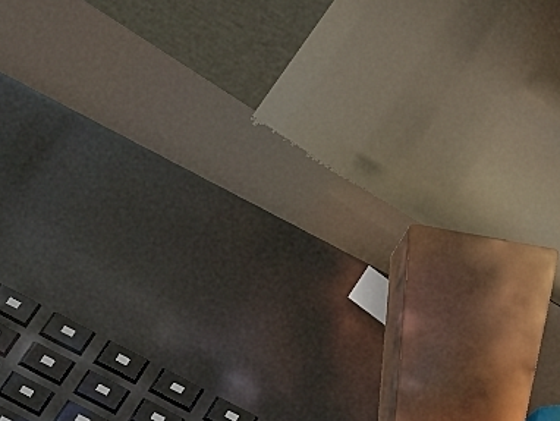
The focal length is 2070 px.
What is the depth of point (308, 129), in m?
0.84
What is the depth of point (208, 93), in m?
0.83
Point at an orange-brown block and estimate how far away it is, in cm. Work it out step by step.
Pixel: (437, 286)
Edges: (384, 343), (534, 369)
Apparent size = sqrt((534 - 384)^2 + (369 - 343)^2) = 152 px
Physical size: about 5.7 cm
Depth = focal length * physical size / apparent size = 2070 * 5.7 / 152 = 77.6 cm
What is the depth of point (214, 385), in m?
0.76
